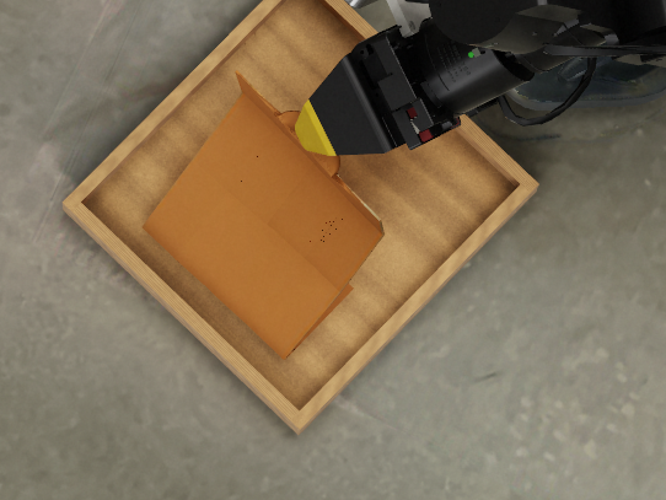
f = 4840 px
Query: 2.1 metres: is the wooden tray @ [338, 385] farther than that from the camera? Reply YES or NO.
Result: YES
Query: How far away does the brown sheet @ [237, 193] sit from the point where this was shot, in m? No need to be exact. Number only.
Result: 2.9
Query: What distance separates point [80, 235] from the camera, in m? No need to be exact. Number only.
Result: 3.0
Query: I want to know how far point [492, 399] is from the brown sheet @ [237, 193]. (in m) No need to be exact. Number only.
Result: 0.2
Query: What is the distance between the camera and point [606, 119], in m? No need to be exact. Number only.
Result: 3.0
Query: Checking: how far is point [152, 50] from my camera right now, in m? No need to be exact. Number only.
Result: 3.0
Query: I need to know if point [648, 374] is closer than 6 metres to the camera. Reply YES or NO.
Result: YES
